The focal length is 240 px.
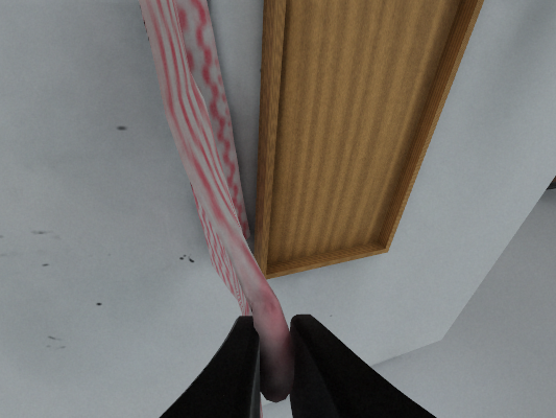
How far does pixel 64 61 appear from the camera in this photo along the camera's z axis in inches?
6.12

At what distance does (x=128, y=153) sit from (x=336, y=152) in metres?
0.205

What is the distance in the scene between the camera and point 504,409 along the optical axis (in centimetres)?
60.7

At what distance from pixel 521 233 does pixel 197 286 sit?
67.74 inches

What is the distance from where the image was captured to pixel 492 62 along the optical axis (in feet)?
1.014

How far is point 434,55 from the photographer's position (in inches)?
10.37

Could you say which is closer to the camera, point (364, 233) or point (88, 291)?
point (88, 291)

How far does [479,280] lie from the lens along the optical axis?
24.71 inches

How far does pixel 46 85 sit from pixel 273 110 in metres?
0.165

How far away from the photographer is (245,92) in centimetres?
21.3

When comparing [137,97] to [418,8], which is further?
[418,8]

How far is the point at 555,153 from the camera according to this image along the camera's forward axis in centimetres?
46.6

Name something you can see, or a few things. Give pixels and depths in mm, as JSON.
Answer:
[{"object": "pink striped towel", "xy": [213, 142], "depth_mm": 91}, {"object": "wooden tray", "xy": [421, 142], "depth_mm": 297}]

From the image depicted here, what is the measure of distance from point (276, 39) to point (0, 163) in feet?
0.746

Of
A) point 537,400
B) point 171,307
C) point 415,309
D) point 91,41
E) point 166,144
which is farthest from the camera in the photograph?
point 537,400

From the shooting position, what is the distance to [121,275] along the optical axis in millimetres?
249

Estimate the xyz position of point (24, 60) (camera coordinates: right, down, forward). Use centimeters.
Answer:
(-16.9, -9.9, 14.7)

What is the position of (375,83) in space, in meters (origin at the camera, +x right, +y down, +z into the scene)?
(0.094, -0.124, 0.251)
